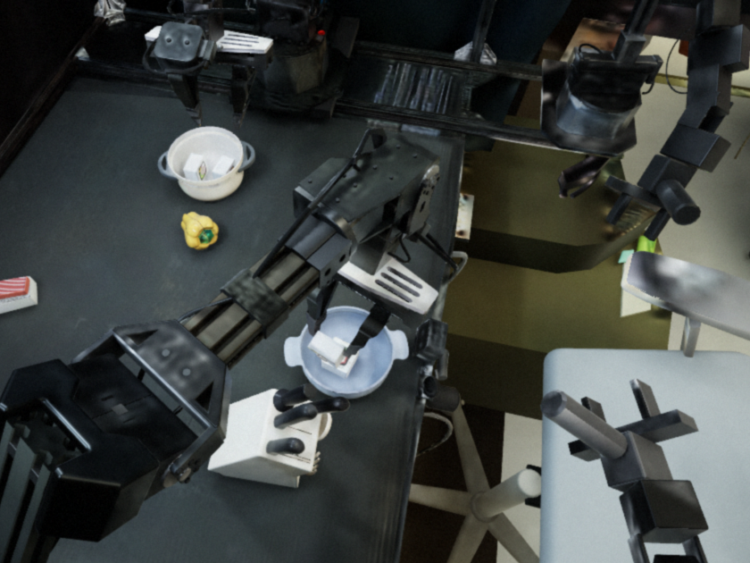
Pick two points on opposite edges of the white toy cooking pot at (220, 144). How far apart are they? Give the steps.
Physical span ≈ 12.5 cm
Edges: (175, 140), (240, 183)
Apparent span = √((240 - 175)² + (183 - 140)²) = 78 px
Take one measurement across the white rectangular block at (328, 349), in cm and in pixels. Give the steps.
Physical span ≈ 4.3 cm
Edges: (312, 339), (342, 359)
Apparent span = √((342 - 312)² + (359 - 339)²) = 36 px
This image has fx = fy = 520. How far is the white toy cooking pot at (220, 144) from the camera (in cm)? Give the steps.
Distance from the camera = focal length · physical span / apparent span = 520 · 12.5 / 78 = 83.3 cm
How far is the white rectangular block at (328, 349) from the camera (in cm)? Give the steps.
Distance from the camera = focal length · physical span / apparent span = 520 · 4.3 / 36 = 62.1 cm
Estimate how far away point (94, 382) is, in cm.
31.4
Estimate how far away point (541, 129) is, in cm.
87.7
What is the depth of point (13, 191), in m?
0.85
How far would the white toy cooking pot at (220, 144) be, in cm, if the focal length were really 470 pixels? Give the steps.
Distance from the camera = focal length · physical span / apparent span = 470 · 12.5 / 78 = 75.3 cm
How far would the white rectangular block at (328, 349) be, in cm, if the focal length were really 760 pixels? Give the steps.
Distance from the camera = focal length · physical span / apparent span = 760 · 4.3 / 36 = 90.8 cm
